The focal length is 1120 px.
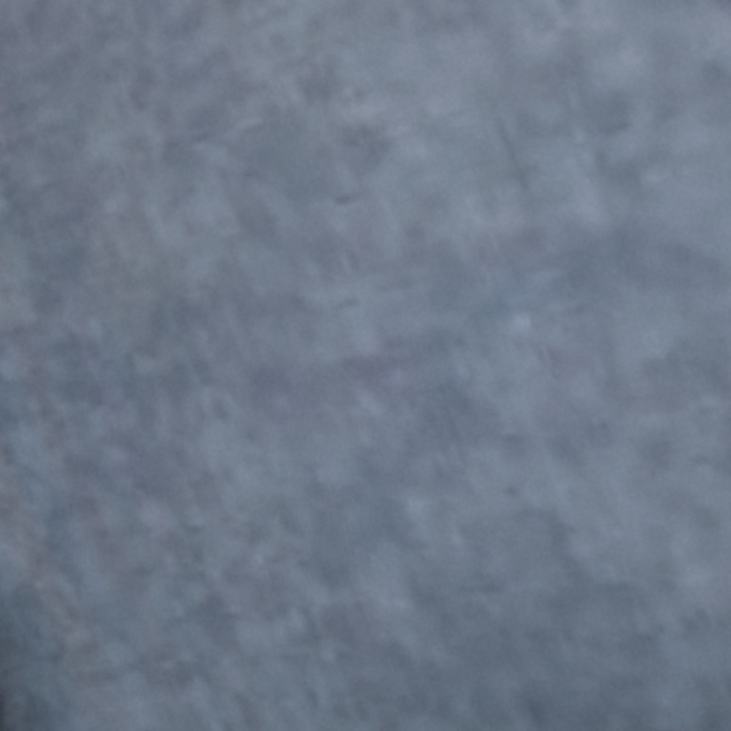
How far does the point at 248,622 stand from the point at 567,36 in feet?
0.53

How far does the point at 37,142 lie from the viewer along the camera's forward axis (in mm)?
286

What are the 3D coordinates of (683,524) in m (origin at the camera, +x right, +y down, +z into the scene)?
(0.070, 0.035, 0.248)

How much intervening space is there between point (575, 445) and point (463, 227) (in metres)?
0.06

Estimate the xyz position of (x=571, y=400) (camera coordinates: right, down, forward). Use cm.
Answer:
(4.6, 0.8, 25.2)

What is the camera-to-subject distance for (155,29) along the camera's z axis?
0.889ft

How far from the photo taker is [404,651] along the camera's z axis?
27.3 centimetres

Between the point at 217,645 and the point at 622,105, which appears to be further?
the point at 217,645

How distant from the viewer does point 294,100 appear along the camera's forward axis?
262 mm

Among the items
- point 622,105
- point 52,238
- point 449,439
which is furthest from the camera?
point 52,238

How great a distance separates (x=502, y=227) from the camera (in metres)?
0.25

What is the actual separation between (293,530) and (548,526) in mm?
63

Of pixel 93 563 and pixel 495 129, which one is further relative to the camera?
pixel 93 563

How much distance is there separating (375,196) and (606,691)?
0.12 metres

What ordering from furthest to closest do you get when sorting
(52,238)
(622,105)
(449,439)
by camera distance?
1. (52,238)
2. (449,439)
3. (622,105)

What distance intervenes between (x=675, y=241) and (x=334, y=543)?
108 millimetres

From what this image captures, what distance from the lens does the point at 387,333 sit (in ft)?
0.86

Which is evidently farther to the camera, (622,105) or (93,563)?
(93,563)

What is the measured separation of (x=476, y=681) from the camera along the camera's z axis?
26.9 centimetres

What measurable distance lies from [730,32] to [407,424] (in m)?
0.11

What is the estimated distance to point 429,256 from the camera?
0.26 m

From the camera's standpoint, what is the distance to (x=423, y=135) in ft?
0.83

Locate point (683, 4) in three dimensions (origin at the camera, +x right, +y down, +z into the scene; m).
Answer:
(0.068, -0.077, 0.231)
